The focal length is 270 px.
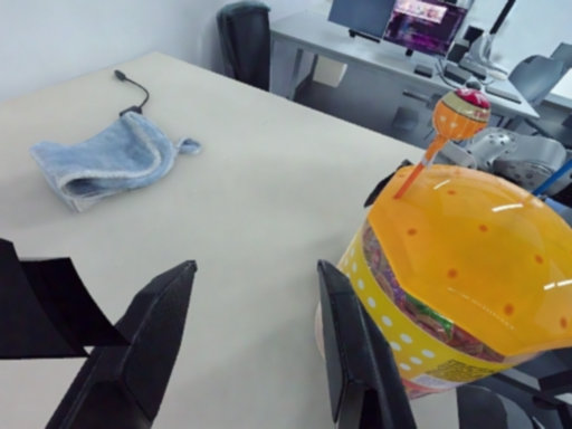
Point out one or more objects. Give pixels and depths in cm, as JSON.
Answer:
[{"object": "black cable", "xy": [121, 78], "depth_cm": 62.5}, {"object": "blue lollipop", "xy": [535, 193], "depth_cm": 18.8}, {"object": "light blue cloth", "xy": [137, 153], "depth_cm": 43.9}, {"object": "orange lollipop", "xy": [453, 116], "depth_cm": 13.6}]

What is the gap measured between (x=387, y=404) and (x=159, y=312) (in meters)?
0.066

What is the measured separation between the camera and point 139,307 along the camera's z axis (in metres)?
0.080

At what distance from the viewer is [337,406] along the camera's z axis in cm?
7.1

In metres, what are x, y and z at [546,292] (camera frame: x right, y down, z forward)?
(0.133, 0.040, 0.140)

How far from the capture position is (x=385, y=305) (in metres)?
0.184

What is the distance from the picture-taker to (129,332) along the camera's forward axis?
0.240 ft

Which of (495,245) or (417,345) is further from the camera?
(417,345)

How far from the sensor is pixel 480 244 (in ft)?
0.490

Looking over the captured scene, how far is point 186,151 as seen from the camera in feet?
1.608

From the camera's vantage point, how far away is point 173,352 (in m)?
0.093

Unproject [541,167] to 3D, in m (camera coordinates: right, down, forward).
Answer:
(0.310, -0.058, 0.332)

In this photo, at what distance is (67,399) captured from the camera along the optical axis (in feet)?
0.216

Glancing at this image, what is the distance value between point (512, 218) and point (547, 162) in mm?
262

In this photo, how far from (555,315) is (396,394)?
0.132 m

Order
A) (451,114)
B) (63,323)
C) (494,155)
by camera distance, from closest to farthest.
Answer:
(63,323)
(451,114)
(494,155)

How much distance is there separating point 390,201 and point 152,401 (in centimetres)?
16.4

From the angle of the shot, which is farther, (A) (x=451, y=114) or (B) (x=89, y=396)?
(A) (x=451, y=114)
